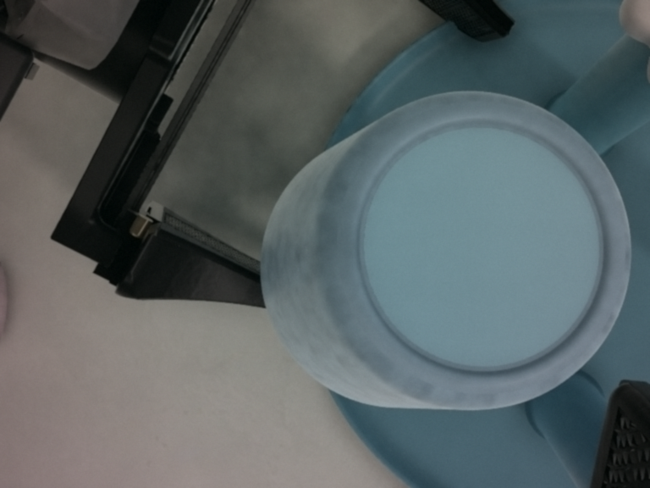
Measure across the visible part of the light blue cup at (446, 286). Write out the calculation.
Actual size ≈ 5.3 cm
Edges: (446, 93), (446, 409)
Size in the image = 409 - 93 = 316 px
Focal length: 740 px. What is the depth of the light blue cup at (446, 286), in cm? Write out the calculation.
Depth = focal length × actual size / size in the image = 740 × 5.3 / 316 = 12.4 cm
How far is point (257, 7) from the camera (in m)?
0.27
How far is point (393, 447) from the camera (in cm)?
25.8
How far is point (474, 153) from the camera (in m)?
0.12
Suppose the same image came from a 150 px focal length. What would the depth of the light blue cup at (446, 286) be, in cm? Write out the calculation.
Depth = focal length × actual size / size in the image = 150 × 5.3 / 316 = 2.5 cm
